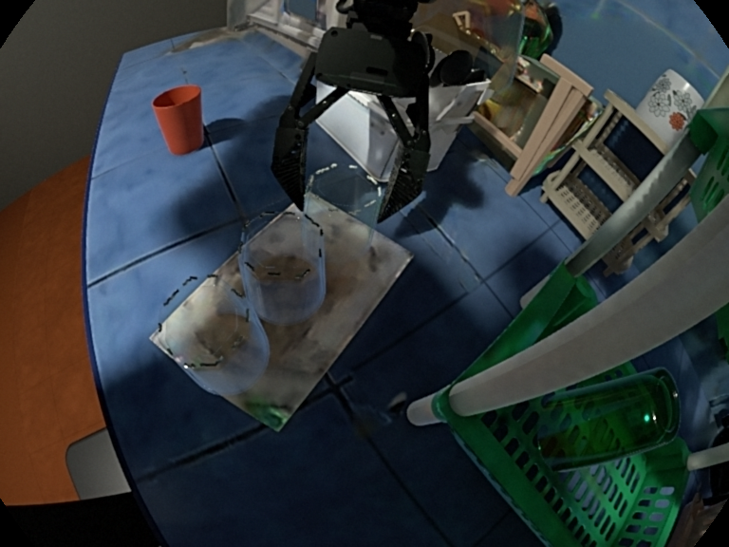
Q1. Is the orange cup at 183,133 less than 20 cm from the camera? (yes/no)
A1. No

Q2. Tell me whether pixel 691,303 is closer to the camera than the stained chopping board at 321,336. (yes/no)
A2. Yes

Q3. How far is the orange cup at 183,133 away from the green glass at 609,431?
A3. 54.0 cm

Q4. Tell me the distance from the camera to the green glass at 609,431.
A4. 13.8 cm

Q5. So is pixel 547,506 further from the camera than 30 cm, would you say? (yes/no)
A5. No

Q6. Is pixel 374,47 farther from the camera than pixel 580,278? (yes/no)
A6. No

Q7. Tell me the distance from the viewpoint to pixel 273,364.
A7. 22.2 cm

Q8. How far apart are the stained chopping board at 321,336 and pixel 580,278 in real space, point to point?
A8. 25.7 cm

